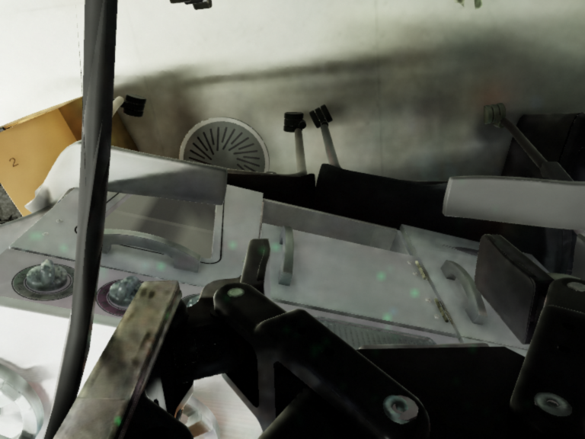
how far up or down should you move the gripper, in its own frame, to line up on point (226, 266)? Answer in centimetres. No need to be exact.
Down 16 cm
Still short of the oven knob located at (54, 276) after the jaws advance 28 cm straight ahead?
No
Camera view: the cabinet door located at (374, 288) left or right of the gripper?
Right
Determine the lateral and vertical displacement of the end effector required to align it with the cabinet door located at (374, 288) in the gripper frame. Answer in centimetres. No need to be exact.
Right 8 cm; down 21 cm
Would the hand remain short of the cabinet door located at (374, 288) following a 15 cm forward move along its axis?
Yes
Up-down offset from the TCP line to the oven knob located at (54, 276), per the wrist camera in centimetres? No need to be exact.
Down 12 cm
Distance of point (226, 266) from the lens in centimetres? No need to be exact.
52 cm
